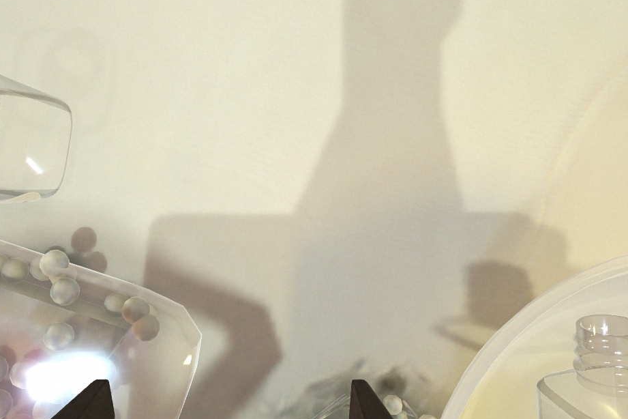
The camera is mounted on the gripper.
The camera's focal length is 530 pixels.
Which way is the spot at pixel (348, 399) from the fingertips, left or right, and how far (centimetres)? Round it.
3 right
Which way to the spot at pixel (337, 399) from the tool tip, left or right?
right
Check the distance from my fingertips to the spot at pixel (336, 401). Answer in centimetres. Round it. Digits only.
3
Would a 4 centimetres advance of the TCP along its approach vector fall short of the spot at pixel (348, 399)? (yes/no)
No.
